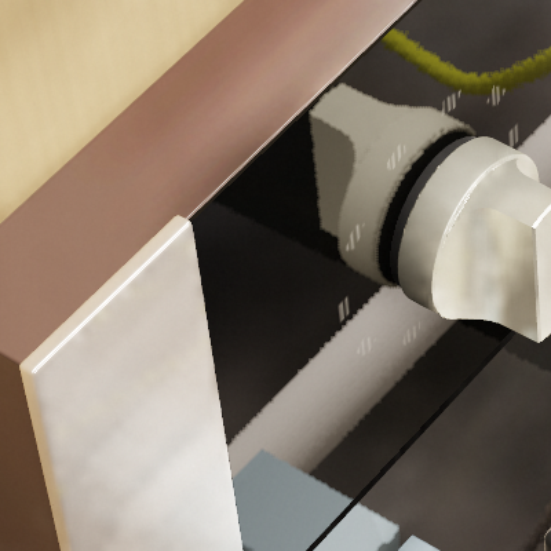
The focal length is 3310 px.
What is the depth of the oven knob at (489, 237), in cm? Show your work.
Actual size: about 3.8 cm
Edges: (468, 319), (513, 148)
Size in pixels = sqrt((513 - 468)^2 + (319 - 148)^2) = 177 px
Depth = focal length * actual size / size in pixels = 3310 * 3.8 / 177 = 71.1 cm
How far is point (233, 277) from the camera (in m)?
0.63
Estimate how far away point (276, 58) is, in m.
0.63
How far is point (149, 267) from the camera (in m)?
0.60
